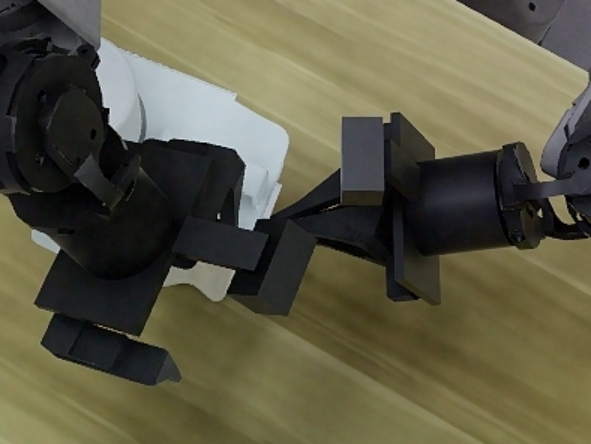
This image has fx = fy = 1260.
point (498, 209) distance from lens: 71.0 cm
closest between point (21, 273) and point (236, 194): point (236, 194)
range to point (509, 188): 69.3 cm
